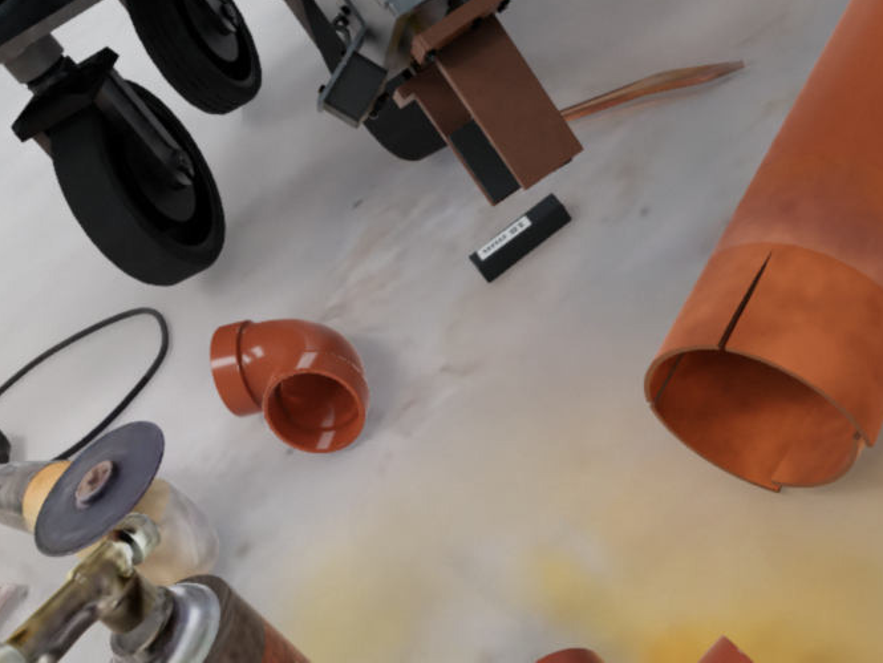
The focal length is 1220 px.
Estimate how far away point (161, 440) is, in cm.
76.7
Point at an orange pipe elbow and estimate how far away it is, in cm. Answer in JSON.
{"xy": [323, 378], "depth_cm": 89.3}
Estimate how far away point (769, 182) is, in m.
0.61
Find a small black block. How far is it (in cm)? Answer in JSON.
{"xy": [530, 226], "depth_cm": 86.5}
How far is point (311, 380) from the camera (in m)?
0.90
